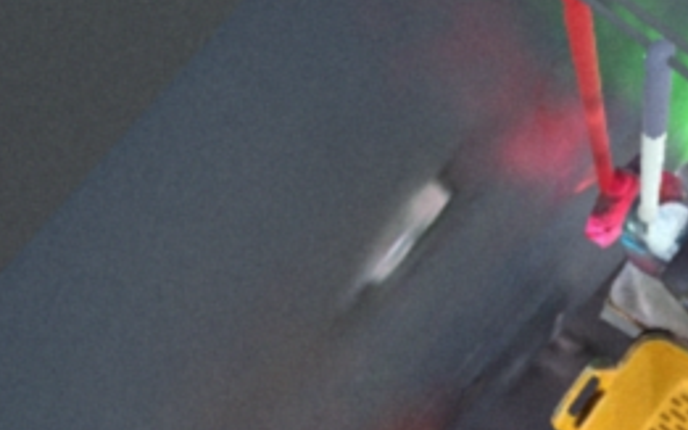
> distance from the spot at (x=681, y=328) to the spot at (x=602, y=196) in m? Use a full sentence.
Going straight from the spot at (x=681, y=328) to the spot at (x=602, y=196) covers 0.44 m.
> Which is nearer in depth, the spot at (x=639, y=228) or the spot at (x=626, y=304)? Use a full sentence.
In this photo, of the spot at (x=639, y=228) and the spot at (x=626, y=304), the one closer to the camera is the spot at (x=639, y=228).
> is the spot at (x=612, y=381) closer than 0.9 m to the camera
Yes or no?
No
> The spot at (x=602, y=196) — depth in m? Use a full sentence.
The spot at (x=602, y=196) has a depth from the camera of 1.21 m.
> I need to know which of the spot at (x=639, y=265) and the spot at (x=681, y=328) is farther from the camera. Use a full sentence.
For the spot at (x=639, y=265) versus the spot at (x=681, y=328), the deeper object is the spot at (x=681, y=328).
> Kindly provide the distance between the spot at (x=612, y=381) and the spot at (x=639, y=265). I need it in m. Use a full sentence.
The segment joining the spot at (x=612, y=381) and the spot at (x=639, y=265) has a length of 0.20 m.
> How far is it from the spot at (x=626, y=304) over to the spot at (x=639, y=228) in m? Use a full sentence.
A string stretched from the spot at (x=626, y=304) to the spot at (x=639, y=228) would measure 0.42 m.
